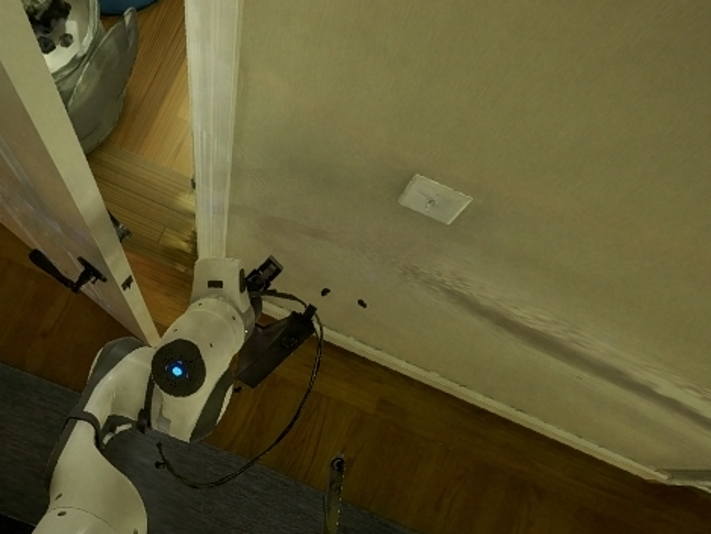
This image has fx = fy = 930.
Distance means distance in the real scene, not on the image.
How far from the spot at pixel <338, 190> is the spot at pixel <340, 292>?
64 centimetres
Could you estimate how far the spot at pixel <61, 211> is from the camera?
123 centimetres
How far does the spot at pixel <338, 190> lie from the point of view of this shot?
140 centimetres
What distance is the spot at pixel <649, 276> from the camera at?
125 centimetres
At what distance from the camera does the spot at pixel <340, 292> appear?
201 centimetres
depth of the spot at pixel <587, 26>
78 centimetres
